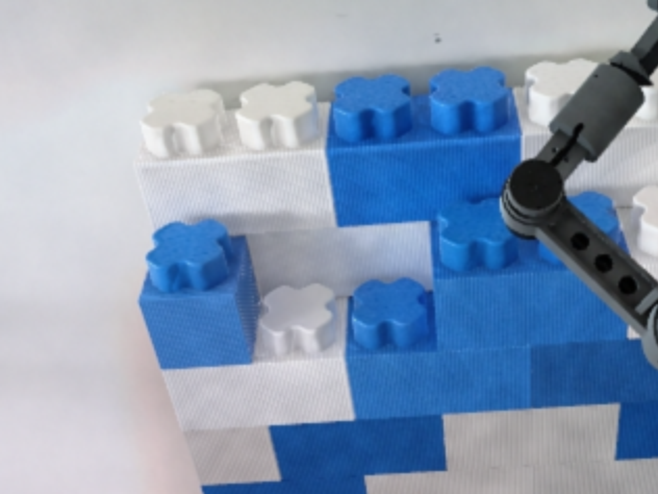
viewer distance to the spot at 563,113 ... 110 centimetres
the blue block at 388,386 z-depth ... 159 centimetres
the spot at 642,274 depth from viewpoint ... 110 centimetres
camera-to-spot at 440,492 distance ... 175 centimetres
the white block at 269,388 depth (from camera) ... 160 centimetres
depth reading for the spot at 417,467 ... 171 centimetres
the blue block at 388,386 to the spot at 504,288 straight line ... 28 centimetres
